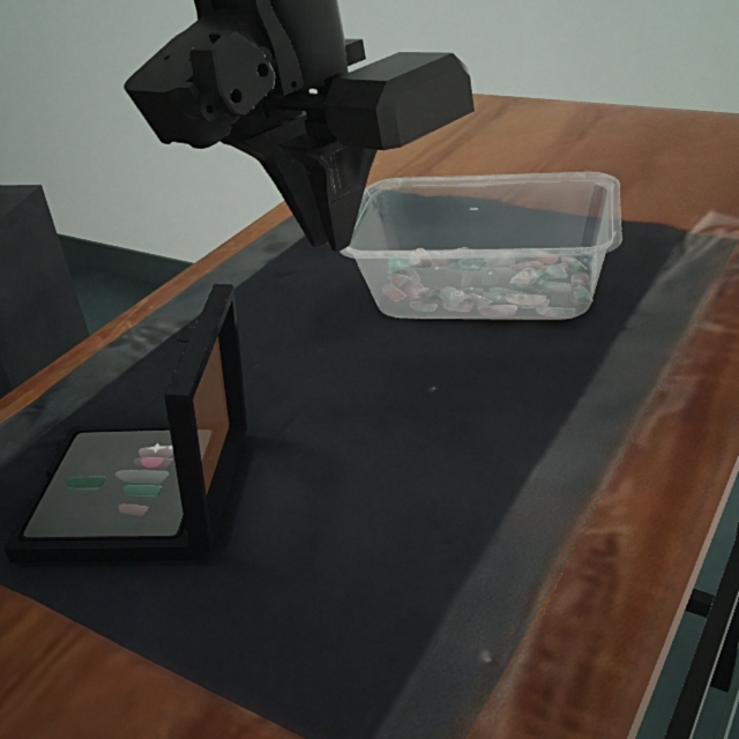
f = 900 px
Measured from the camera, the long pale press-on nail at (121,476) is 45 cm away.
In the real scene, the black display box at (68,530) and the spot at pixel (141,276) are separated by 193 cm, point to point.
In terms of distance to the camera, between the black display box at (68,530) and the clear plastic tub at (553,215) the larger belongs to the clear plastic tub.
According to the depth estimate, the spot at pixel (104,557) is 42 cm from the camera.
